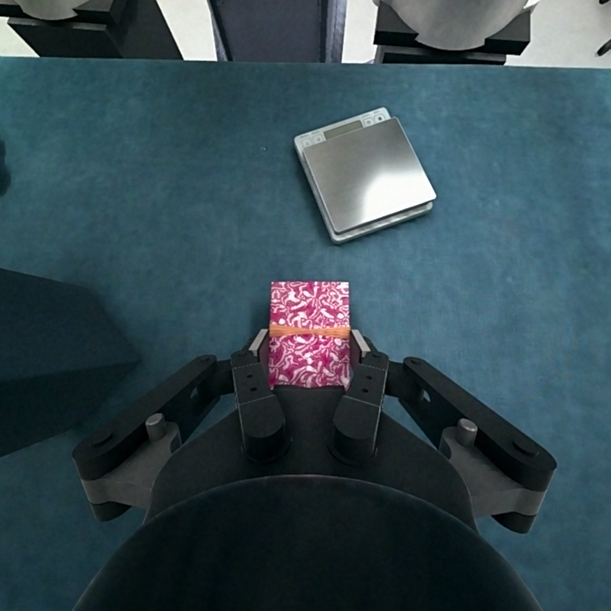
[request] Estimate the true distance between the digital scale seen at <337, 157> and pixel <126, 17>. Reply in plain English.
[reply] Roughly 39.5 cm.
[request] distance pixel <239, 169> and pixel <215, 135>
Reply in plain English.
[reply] Roughly 5.3 cm.
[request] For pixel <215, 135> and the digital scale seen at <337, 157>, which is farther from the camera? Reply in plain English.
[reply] I'd go with pixel <215, 135>.
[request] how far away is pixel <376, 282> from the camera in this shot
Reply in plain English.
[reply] Around 19.9 cm.
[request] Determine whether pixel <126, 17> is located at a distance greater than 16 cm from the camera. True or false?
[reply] True.
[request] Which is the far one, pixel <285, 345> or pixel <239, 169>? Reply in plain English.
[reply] Pixel <239, 169> is further away.
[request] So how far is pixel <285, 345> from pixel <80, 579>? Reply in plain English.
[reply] Around 26.9 cm, point to point.
